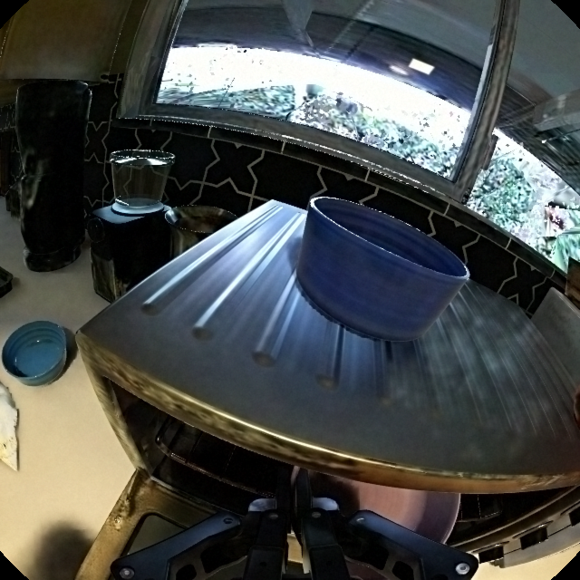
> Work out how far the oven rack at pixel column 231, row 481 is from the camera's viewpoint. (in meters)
0.143 meters
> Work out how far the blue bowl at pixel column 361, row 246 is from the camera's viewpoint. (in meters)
0.114 meters
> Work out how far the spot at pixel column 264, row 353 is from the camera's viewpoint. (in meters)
0.110 meters
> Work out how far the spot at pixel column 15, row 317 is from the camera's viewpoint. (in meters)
0.314 meters
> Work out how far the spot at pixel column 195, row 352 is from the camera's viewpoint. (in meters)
0.101 meters
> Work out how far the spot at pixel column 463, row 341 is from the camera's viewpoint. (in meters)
0.169 meters
